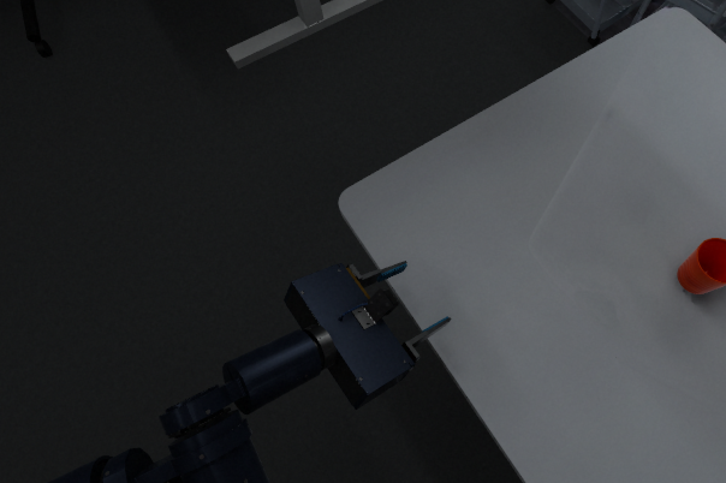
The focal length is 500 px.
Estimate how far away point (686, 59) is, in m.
0.956
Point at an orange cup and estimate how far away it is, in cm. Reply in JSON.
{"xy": [710, 274], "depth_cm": 77.5}
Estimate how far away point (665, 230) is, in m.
0.810
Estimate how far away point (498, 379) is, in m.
0.711
